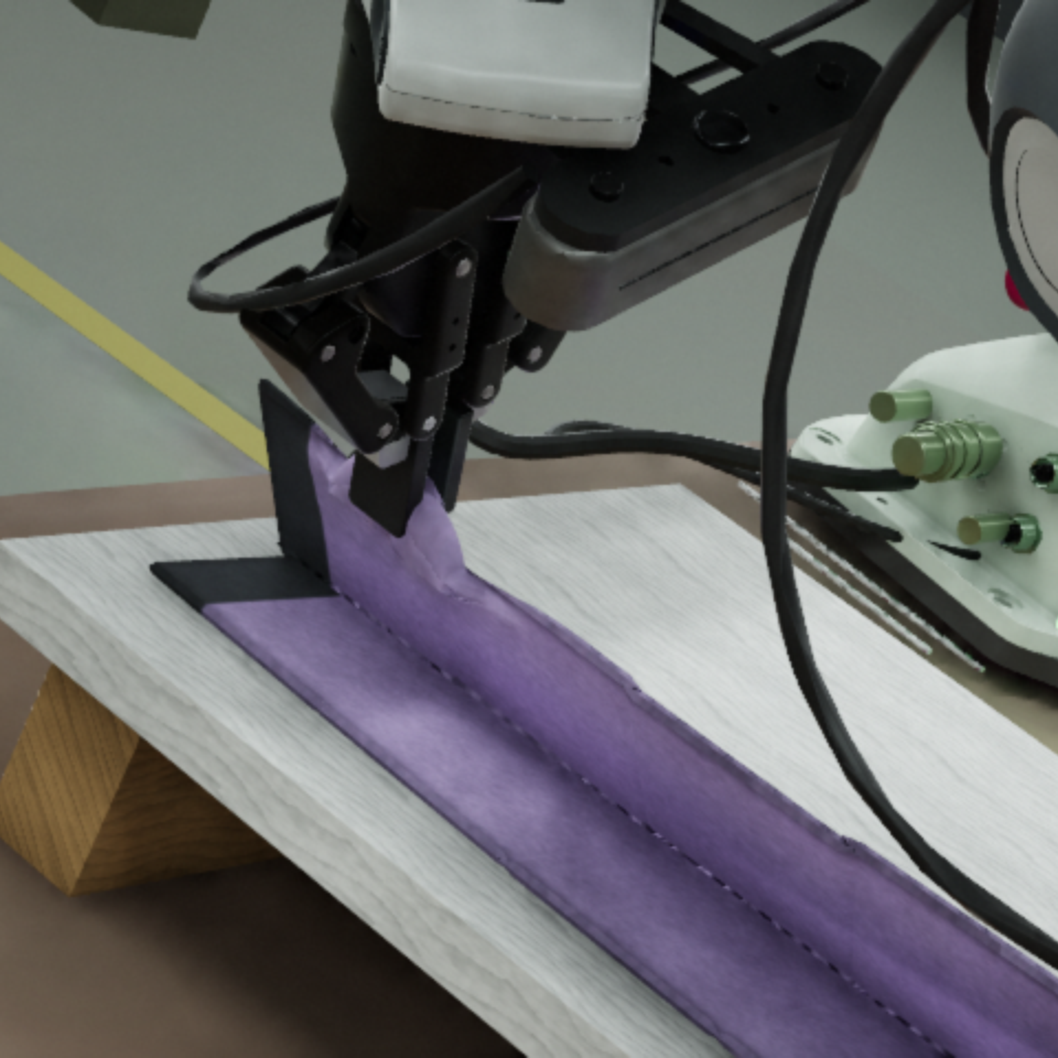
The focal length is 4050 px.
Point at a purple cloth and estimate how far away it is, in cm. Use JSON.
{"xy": [836, 975], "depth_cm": 114.8}
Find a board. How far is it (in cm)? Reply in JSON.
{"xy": [184, 732], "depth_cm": 114.4}
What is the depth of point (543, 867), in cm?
112.9
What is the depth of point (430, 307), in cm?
108.6
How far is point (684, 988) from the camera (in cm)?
109.9
